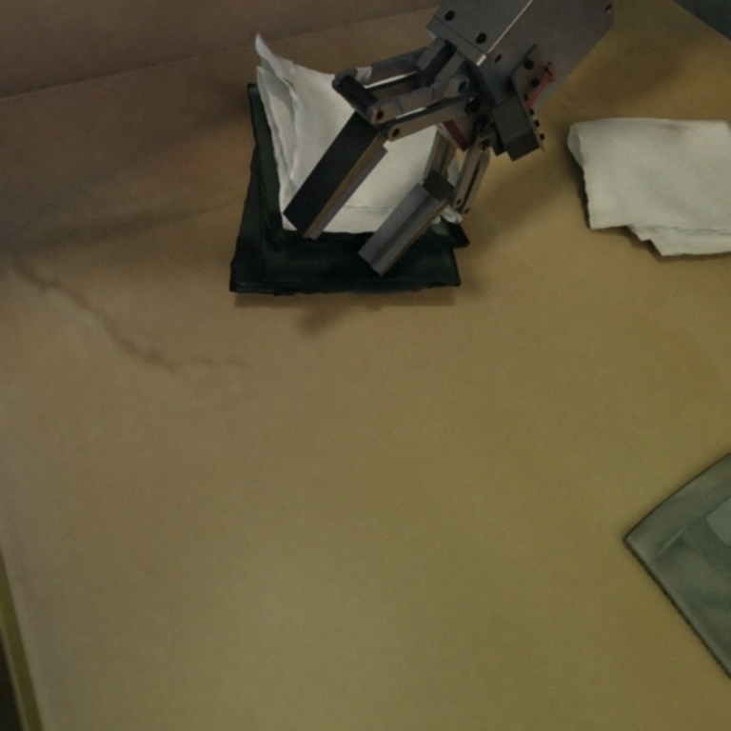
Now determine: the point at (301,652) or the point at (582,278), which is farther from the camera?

point at (582,278)

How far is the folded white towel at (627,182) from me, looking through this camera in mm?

503

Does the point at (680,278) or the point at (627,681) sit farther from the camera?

point at (680,278)

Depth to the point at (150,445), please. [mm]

361

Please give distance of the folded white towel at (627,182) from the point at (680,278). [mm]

99

